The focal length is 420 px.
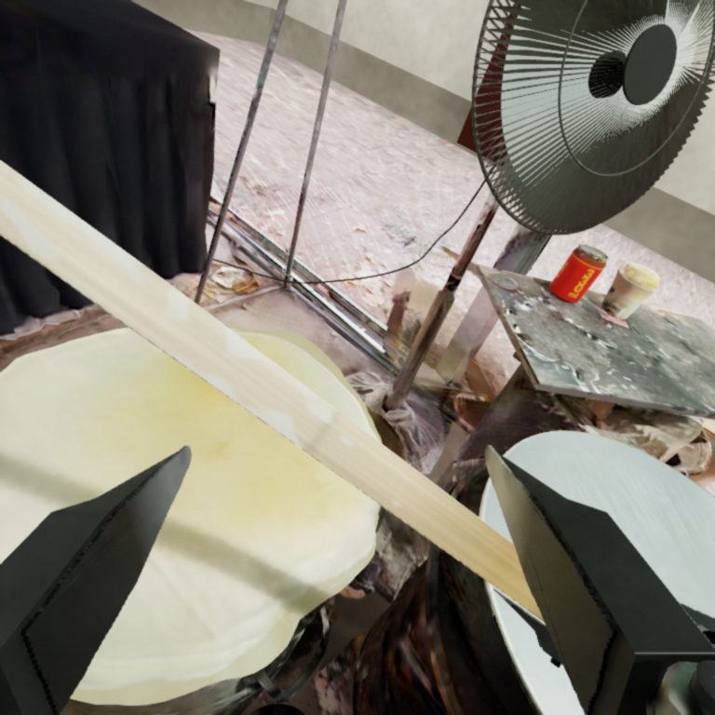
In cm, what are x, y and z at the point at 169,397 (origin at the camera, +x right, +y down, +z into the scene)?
(-20.1, 4.3, 45.2)

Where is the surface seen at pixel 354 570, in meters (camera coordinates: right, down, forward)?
(-0.003, 0.188, 0.374)

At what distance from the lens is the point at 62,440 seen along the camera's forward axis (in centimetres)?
37.8

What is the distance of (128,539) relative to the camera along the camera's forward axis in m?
0.08

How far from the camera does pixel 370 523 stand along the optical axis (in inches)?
16.91

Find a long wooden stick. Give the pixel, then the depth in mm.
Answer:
[111, 287], 181 mm

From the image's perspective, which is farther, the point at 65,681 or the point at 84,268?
the point at 84,268

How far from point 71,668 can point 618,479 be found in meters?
0.57

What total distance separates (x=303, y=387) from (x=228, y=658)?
9.05 inches

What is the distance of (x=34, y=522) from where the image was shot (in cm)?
31.9

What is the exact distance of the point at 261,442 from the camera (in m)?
0.44

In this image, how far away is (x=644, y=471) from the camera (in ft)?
1.73

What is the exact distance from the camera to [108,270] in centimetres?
18.1

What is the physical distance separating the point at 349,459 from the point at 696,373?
2.795ft

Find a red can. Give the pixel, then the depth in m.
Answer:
(589, 260), 0.787 m

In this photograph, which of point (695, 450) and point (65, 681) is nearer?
point (65, 681)

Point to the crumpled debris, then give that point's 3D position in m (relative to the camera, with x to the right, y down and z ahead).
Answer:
(230,274), at (-0.594, -0.389, 1.976)

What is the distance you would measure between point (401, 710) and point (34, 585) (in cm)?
60.7

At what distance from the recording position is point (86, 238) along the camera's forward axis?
7.03 inches

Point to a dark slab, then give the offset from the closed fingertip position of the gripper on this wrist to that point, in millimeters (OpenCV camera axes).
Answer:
[671,346], offset (629, -46, 723)

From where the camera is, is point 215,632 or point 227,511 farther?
point 227,511

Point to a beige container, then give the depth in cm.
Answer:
(637,276), 80.8 cm
